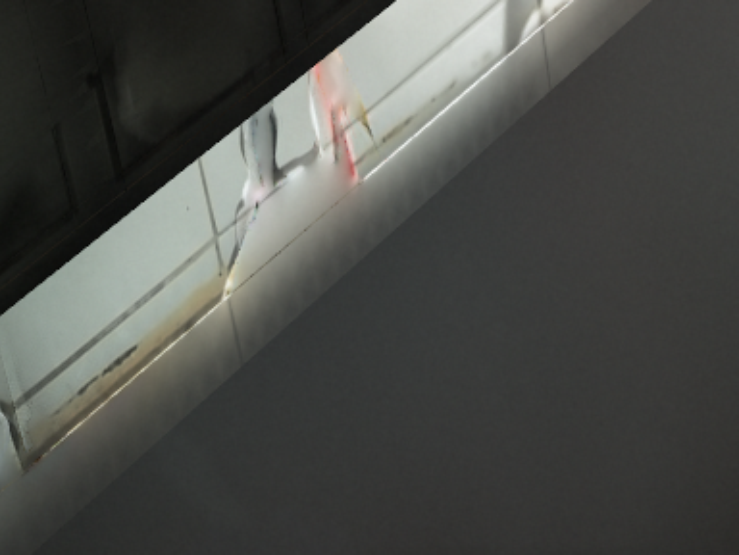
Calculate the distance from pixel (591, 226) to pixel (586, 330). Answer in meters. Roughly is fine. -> 0.1 metres
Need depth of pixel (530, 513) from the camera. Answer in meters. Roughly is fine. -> 2.5 metres
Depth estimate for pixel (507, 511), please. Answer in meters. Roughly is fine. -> 2.5 metres
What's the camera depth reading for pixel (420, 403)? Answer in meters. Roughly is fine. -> 2.3 metres
